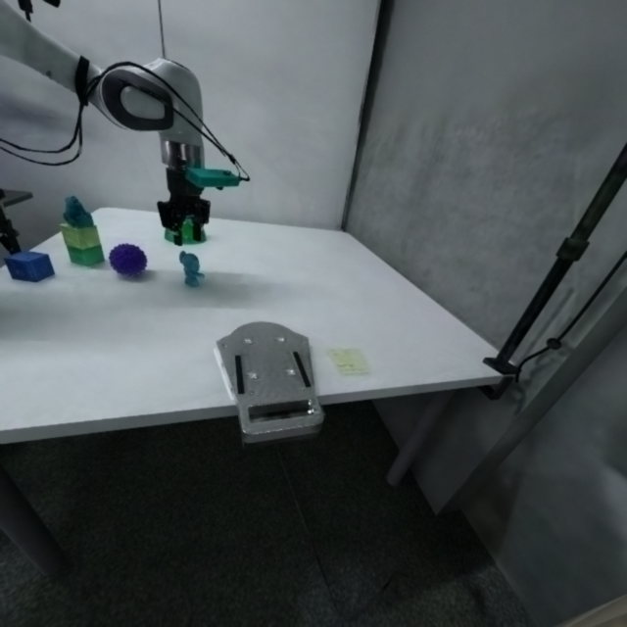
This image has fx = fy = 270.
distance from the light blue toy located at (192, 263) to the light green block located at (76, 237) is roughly 29.4 cm
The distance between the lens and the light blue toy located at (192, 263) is 71.2 cm.
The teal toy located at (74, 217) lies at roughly 67.7 cm from the camera.
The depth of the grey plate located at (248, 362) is 49.8 cm.
